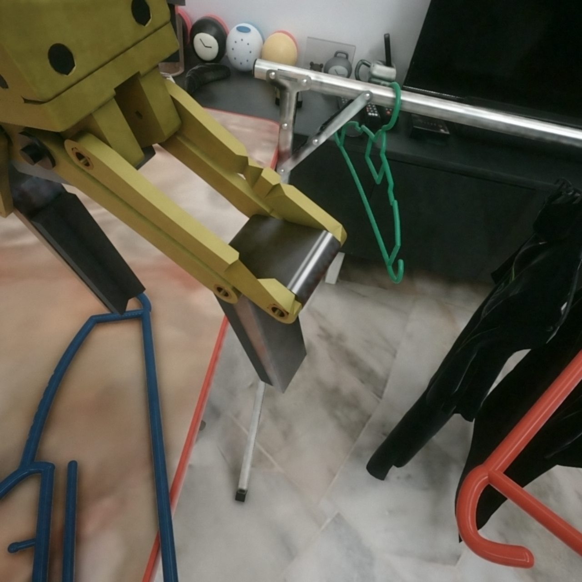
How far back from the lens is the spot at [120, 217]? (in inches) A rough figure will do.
approximately 4 inches

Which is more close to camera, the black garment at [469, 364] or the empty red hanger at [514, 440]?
the empty red hanger

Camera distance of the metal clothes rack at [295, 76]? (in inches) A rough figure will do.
approximately 20 inches

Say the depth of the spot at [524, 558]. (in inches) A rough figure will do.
approximately 6 inches

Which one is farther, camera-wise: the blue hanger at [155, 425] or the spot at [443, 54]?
the spot at [443, 54]

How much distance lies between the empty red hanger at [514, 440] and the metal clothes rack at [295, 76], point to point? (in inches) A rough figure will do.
approximately 19 inches

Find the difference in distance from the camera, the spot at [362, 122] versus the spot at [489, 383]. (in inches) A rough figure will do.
approximately 20 inches

